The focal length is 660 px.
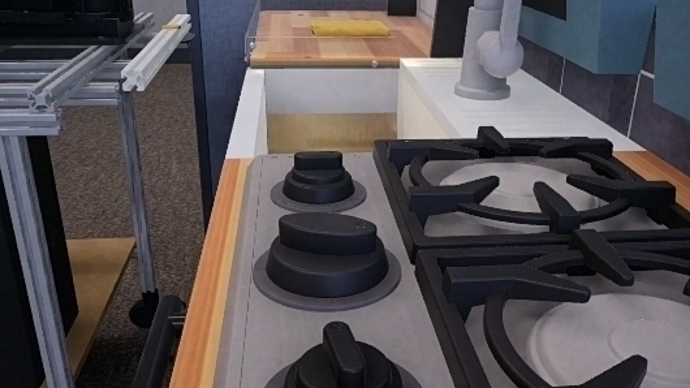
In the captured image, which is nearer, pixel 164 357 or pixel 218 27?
pixel 164 357

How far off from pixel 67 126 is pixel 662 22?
2.193 meters

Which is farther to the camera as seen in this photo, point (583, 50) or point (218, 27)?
point (218, 27)

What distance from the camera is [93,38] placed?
30.08 inches

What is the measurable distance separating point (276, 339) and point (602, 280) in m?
0.129

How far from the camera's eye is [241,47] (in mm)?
1109

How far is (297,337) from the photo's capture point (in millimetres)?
218

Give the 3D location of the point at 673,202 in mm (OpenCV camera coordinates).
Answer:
(152, 4, 297)

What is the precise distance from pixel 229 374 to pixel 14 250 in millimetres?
577

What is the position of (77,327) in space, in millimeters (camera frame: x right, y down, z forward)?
(-347, 173, 860)

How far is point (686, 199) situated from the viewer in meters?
0.359

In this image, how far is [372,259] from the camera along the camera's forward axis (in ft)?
0.799

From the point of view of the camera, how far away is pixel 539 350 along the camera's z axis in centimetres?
20.5

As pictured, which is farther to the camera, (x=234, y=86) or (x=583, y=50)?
(x=234, y=86)

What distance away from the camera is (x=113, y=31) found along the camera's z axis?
77.1cm

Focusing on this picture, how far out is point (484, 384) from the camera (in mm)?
180

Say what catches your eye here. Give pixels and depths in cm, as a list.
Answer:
- black bar (160, 350): 32.1 cm
- tap lever (495, 54): 50.7 cm
- knob (346, 373): 16.8 cm

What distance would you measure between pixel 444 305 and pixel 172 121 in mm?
2203
